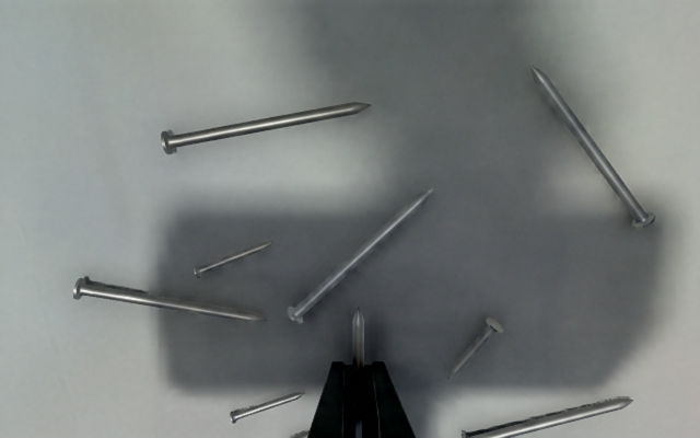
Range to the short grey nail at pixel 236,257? About 16.1 cm.
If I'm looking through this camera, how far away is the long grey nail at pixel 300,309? About 16.4 cm.
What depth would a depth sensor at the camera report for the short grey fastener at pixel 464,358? About 17.2 cm.
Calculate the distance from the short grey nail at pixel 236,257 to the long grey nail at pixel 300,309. About 2.5 cm.
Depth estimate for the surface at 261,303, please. About 16.9 cm.
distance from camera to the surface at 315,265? About 16.5 cm.
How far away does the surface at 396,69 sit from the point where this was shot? About 14.6 cm.
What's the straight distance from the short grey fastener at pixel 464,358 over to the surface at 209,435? About 9.1 cm.
